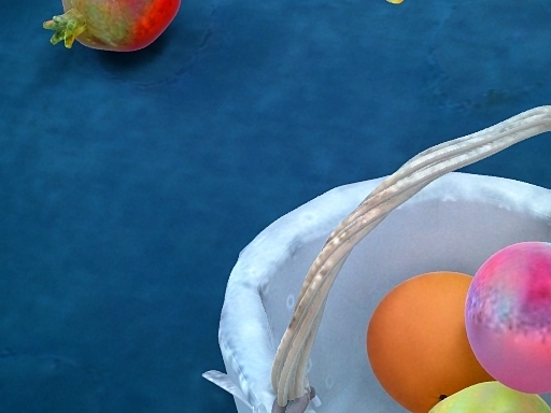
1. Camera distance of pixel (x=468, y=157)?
Roughly 30.4 inches.
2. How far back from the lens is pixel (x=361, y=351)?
Roughly 37.3 inches.
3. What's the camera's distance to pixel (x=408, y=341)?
Roughly 34.9 inches.
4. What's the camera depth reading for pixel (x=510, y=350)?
Roughly 32.2 inches.
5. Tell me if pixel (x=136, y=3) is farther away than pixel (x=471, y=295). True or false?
True.
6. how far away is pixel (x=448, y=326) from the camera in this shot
Roughly 34.7 inches.
